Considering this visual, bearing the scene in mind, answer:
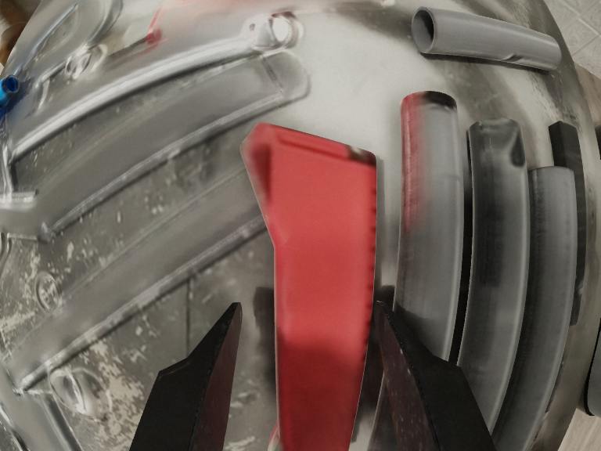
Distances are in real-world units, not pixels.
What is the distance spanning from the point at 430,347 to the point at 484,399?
3.5cm

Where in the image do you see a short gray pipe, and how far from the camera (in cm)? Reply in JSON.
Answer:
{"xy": [508, 37], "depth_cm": 8.2}

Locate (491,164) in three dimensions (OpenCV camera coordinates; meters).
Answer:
(0.066, -0.021, 0.079)

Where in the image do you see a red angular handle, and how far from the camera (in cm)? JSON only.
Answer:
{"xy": [318, 275], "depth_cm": 7.4}

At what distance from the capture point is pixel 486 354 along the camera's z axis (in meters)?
0.07

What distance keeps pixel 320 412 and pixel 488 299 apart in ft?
0.21

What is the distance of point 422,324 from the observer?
0.07m

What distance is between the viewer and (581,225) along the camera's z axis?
8.5cm

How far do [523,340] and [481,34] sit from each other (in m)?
0.13

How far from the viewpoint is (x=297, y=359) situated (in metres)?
0.07

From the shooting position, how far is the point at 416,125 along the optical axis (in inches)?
3.12

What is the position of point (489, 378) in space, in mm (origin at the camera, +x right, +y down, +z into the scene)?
(64, 52, 69)

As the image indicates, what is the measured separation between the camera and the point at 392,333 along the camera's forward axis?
66 millimetres

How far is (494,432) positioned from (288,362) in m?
0.10

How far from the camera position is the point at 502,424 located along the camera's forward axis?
7.4 centimetres

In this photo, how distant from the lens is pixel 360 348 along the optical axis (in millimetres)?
73
